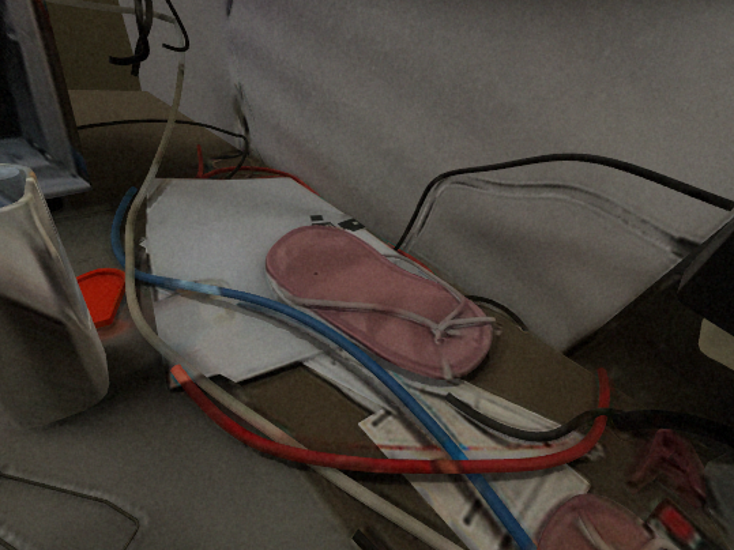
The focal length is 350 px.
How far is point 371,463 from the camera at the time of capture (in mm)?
156

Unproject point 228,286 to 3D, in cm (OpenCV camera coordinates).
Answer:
(-9.9, 0.7, 24.2)

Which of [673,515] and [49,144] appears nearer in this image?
[673,515]

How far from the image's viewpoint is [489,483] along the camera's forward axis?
0.170m

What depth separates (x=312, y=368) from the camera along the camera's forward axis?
0.205 m

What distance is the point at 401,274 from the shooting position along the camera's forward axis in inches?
10.76

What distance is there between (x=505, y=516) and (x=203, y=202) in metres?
0.301

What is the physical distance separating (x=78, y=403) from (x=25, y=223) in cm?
9.3

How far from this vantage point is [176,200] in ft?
0.957

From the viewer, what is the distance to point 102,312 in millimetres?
209

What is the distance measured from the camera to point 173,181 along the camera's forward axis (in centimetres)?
30.6

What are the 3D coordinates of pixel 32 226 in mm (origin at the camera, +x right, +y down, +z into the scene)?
(-112, -17, 112)

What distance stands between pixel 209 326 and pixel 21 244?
0.112m

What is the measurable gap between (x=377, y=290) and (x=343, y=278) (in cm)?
2.6

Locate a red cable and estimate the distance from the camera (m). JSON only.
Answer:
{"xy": [360, 462], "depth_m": 0.156}

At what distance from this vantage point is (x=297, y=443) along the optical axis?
6.55 inches

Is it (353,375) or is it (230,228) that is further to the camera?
(230,228)

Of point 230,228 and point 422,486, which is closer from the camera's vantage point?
point 422,486

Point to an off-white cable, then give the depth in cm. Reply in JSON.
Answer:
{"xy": [196, 376], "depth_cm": 18.1}
